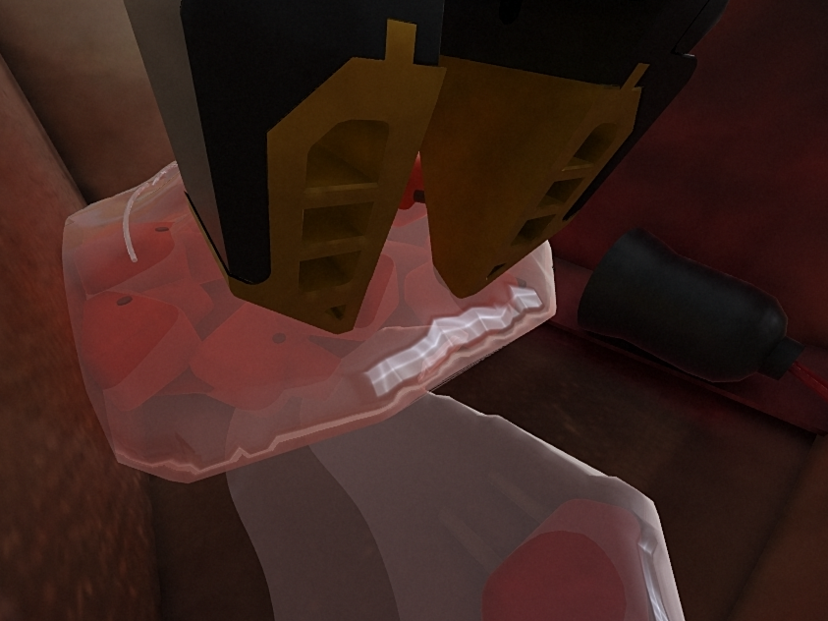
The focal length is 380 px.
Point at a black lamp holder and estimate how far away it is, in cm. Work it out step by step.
Position in the image: (674, 292)
Endpoints: (708, 381), (748, 283)
Apparent span = sqrt((748 - 708)**2 + (381 - 283)**2) = 106 px
Real span ~ 3.1 cm
Depth = focal length * real span / apparent span = 380 * 3.1 / 106 = 11.1 cm
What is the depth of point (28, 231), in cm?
9.3
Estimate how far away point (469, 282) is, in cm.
10.4
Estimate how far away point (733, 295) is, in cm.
10.8
